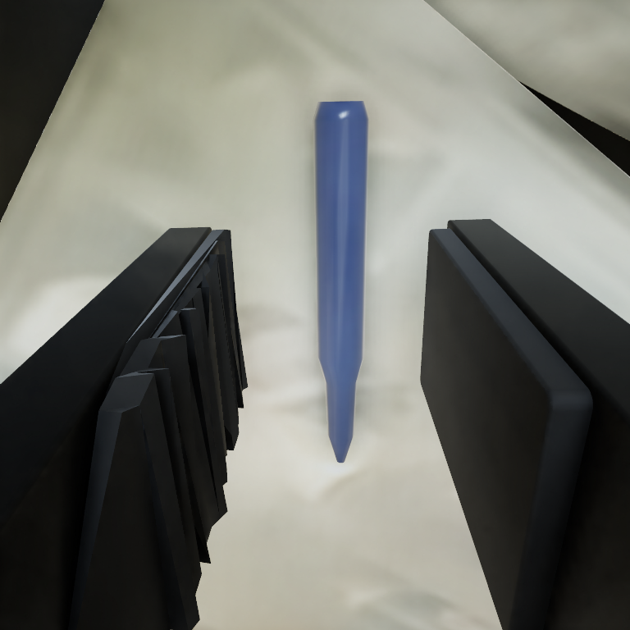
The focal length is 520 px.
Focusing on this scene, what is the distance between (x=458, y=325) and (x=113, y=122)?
7.6 centimetres

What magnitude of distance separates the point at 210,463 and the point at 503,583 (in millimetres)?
33

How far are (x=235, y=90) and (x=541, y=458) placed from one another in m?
0.083

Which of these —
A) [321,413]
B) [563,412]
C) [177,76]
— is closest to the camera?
[563,412]

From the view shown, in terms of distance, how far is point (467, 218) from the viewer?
104 mm

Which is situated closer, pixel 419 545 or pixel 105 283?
pixel 105 283

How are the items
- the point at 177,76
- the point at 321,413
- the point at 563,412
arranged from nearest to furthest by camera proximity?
the point at 563,412
the point at 177,76
the point at 321,413

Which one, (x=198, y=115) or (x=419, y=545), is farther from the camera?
(x=419, y=545)

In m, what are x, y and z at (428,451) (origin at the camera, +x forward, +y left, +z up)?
(0.126, -0.027, -0.033)

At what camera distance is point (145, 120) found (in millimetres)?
98

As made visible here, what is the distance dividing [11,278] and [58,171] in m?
0.026

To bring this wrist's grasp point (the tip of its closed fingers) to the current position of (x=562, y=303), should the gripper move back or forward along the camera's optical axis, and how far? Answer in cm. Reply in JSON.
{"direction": "back", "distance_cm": 3.5}

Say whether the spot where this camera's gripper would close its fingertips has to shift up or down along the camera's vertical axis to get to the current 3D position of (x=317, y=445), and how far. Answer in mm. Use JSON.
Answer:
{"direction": "down", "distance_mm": 32}

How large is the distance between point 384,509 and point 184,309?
99mm

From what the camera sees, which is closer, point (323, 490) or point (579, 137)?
point (579, 137)

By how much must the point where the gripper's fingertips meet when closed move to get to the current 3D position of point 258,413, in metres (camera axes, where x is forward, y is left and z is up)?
(0.038, 0.016, -0.023)

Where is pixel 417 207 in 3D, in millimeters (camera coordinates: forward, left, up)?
(104, -20, 21)

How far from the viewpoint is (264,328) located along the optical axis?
4.49 inches

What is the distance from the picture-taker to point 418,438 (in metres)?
0.125

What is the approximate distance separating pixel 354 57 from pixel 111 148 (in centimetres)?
4.9

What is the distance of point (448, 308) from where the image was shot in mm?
67

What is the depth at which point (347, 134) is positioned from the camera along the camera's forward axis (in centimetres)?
8.9

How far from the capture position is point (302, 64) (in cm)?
9.4

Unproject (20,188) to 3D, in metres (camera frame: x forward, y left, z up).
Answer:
(0.103, 0.058, 0.025)

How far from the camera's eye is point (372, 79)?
0.311 ft

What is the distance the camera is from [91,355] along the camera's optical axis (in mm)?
43

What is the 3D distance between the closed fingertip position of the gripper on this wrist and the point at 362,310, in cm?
2.1
